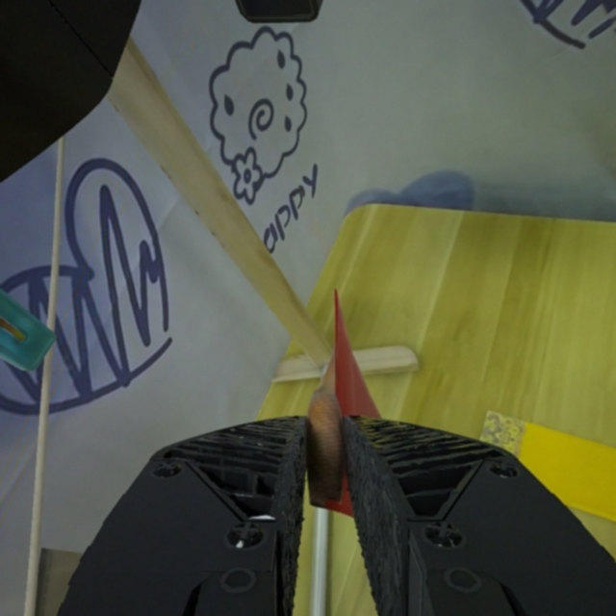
Query: Tell me the distance from the viewpoint to the red rectangular strip at 350,395.
Result: about 0.18 metres
Query: Tell me the distance from the viewpoint to the wooden drying stand at 179,160.
Result: about 0.29 metres
Query: Tell me the distance from the viewpoint to pixel 90,40.
Result: about 0.09 metres
